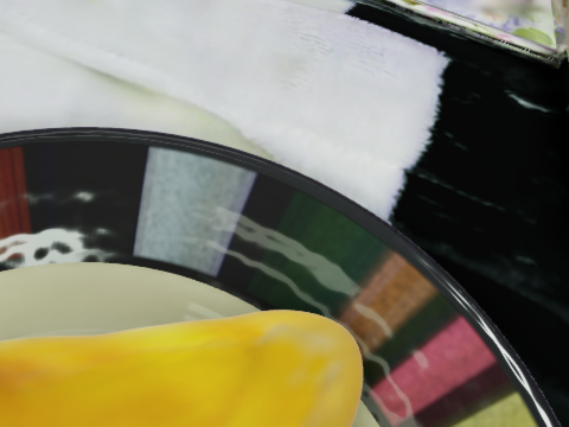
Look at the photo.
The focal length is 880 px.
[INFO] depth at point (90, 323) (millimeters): 213
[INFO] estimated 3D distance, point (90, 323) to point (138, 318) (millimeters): 12
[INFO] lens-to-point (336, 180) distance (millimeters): 229
